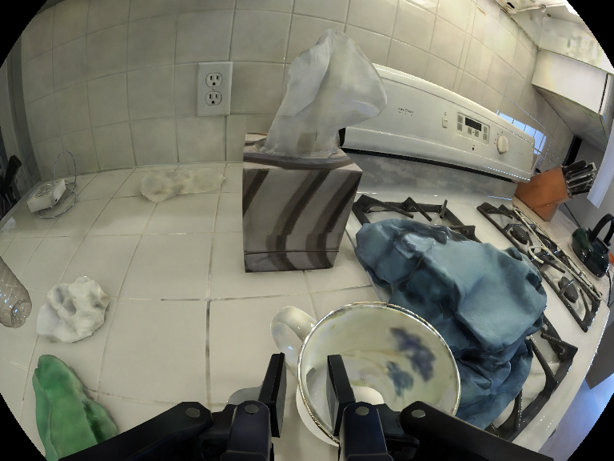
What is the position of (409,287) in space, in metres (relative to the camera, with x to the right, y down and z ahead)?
(0.104, 0.058, 0.221)

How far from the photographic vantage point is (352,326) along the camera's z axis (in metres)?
0.141

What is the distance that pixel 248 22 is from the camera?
0.320 metres

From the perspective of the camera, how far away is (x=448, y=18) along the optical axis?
34.5 centimetres

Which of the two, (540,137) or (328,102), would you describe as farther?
(540,137)

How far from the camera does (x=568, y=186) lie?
0.471 m

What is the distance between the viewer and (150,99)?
0.365 m

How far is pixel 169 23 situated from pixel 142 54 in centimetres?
8.0

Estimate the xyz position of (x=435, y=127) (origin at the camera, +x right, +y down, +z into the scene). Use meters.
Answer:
(0.262, -0.210, 0.409)

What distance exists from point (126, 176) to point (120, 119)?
0.423 ft

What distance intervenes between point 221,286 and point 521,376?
1.165 ft

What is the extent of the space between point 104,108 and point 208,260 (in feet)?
1.443

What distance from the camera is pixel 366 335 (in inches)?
5.87

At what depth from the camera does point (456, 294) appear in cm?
17.3

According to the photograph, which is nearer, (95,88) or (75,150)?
(95,88)

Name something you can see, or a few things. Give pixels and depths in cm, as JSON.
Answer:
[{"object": "white crumpled paper", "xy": [73, 306], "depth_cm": 16.4}, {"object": "knife block", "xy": [551, 190], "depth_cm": 54.3}, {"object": "striped tissue box", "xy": [307, 193], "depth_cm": 21.7}, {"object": "stove grate", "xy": [550, 334], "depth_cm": 22.0}]

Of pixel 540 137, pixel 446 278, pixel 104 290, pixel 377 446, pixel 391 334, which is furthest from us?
pixel 540 137

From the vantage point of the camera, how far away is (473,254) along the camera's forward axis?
0.219 meters
